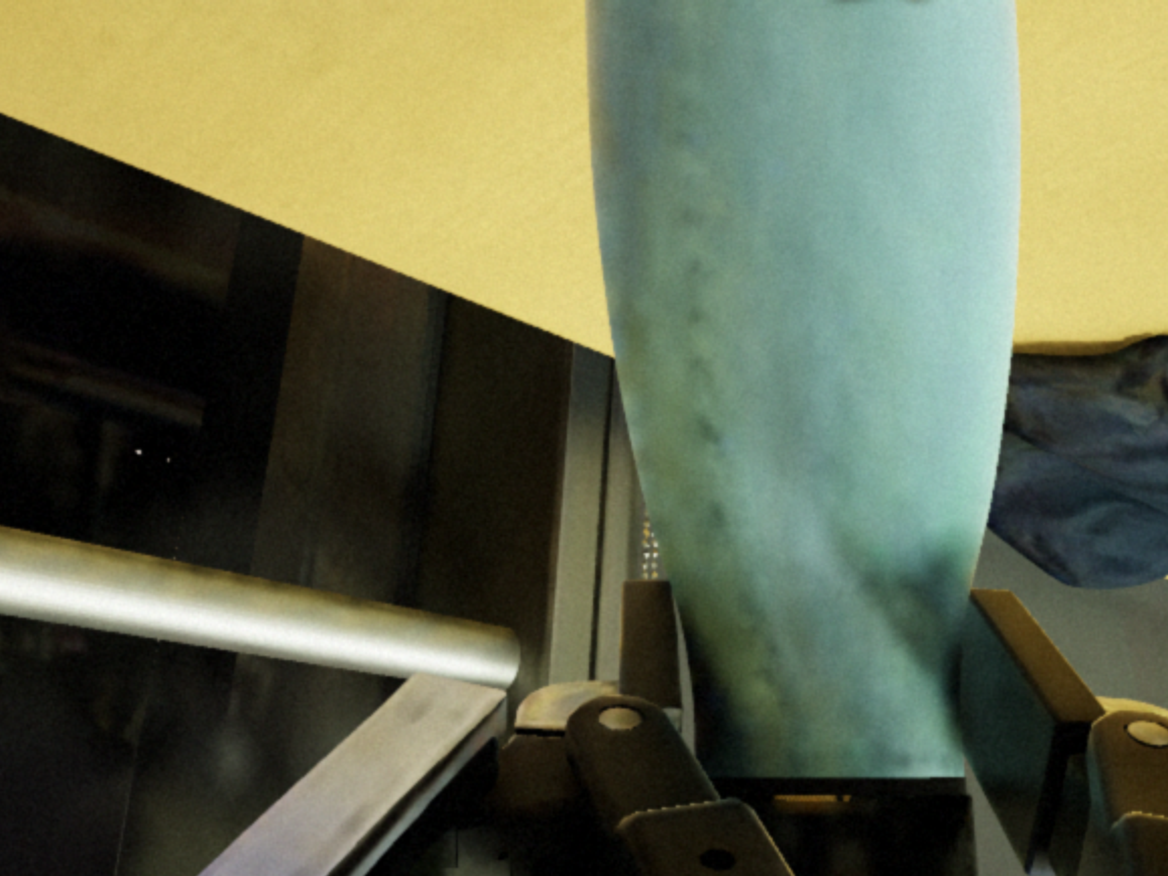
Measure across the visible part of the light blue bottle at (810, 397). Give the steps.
Actual span: about 5.3 cm
Endpoints: (621, 397), (1006, 397)
Span in the image = 1006 - 621 = 385 px
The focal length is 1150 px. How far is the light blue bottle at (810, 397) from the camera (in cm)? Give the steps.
Distance from the camera = focal length * actual span / span in the image = 1150 * 5.3 / 385 = 15.8 cm
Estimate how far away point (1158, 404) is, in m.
0.577
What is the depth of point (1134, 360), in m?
0.580
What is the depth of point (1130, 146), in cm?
43.6
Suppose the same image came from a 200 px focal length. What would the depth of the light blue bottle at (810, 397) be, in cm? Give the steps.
Distance from the camera = focal length * actual span / span in the image = 200 * 5.3 / 385 = 2.8 cm
